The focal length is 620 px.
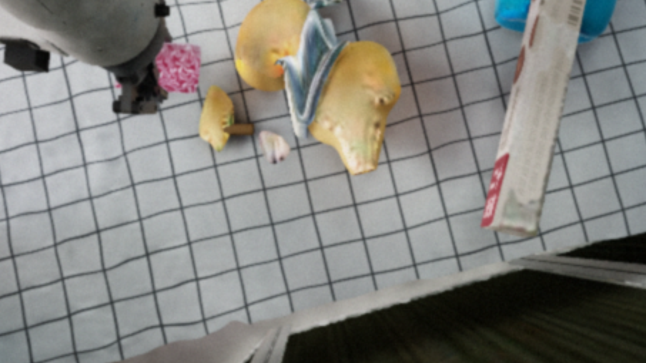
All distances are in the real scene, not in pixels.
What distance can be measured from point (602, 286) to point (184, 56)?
2.068 ft

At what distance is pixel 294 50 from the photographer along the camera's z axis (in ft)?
2.055

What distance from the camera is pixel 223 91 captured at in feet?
2.247

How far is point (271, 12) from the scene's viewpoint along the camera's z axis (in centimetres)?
63.0

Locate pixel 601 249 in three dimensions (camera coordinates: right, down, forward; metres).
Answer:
(0.498, 0.123, 1.119)

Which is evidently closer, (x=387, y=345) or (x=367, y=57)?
(x=367, y=57)

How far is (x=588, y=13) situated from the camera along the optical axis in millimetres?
646

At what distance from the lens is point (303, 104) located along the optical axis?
633mm

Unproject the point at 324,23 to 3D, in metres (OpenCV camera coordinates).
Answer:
(0.002, -0.173, 0.678)

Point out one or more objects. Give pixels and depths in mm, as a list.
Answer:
- yellow plush toy [354, 81]: 617 mm

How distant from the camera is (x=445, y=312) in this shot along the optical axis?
98.7 centimetres

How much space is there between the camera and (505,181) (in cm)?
58.2

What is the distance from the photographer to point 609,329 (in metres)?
0.638

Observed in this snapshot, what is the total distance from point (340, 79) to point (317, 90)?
2.6cm

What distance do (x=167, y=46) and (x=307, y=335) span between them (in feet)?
2.180

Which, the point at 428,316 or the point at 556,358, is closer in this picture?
the point at 556,358

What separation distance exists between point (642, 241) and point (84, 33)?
995 mm

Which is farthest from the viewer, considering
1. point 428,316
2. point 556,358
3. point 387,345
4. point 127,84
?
point 428,316
